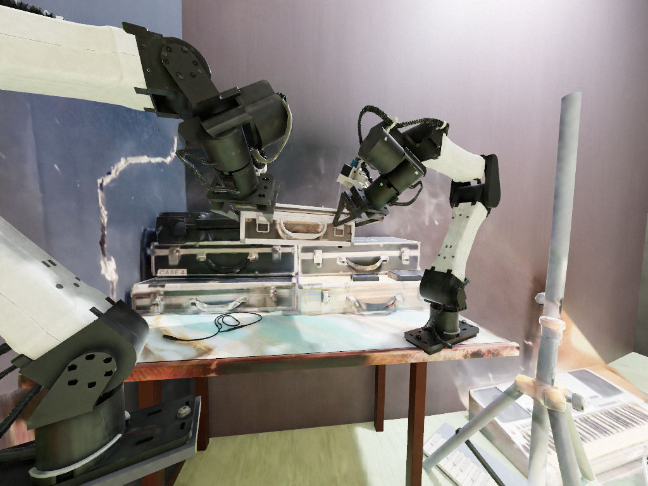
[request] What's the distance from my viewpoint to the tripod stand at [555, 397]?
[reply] approx. 53.9 centimeters
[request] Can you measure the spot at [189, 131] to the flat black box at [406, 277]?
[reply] approx. 66.4 centimeters
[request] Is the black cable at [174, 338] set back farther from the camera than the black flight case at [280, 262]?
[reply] nope
